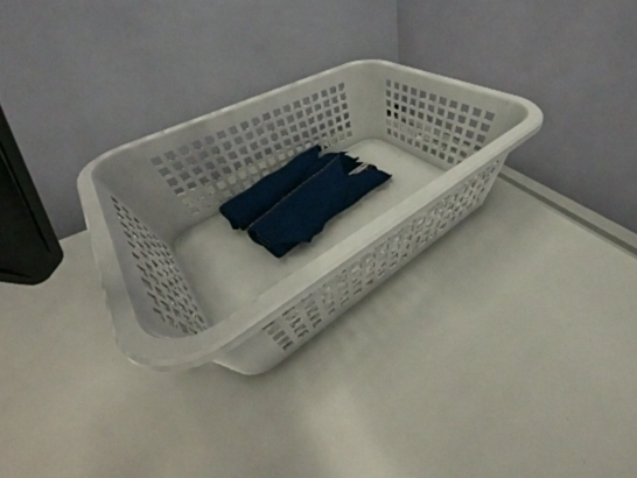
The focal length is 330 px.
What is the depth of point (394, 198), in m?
0.378
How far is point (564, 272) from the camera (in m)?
0.287
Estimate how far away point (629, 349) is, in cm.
23.4
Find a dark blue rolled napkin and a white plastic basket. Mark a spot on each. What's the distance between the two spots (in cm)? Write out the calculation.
Dark blue rolled napkin: pixel (314, 194), depth: about 35.5 cm
White plastic basket: pixel (359, 244), depth: about 19.4 cm
Difference in the image plane: about 6.1 cm
Depth difference = 35.5 - 19.4 = 16.1 cm
Straight-line distance = sqrt(difference in the image plane^2 + depth difference^2) = sqrt(6.1^2 + 16.1^2) = 17.2 cm
